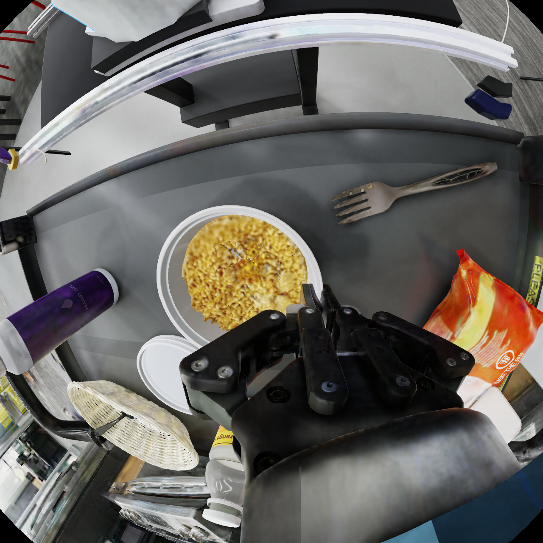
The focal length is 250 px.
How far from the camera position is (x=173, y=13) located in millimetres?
122

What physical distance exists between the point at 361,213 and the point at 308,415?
0.509 ft

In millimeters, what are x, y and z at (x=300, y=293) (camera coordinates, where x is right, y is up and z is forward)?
(20, -15, 165)

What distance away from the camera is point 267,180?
0.608 ft

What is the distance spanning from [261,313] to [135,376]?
0.285m

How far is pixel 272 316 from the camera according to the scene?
11.6 cm

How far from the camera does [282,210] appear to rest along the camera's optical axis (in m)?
0.192

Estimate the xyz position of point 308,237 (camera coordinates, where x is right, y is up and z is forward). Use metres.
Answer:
(0.030, 0.027, 0.196)

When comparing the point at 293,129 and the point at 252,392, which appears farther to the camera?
the point at 252,392

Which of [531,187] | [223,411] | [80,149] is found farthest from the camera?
[80,149]

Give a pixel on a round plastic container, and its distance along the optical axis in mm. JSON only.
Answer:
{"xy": [202, 333], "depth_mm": 192}

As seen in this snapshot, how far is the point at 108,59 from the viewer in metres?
0.151

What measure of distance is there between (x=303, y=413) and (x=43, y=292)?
41.7cm

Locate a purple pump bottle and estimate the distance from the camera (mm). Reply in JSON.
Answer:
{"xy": [78, 301], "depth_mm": 184}

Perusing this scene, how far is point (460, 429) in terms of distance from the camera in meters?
0.030

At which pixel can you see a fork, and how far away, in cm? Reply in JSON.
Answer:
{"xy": [379, 194], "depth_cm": 17.2}

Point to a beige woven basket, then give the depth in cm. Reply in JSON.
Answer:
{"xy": [118, 401], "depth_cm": 25.2}

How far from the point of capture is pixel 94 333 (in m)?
0.279

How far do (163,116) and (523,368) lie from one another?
4.813 ft

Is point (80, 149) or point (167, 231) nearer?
point (167, 231)

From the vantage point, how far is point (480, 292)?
13.9cm
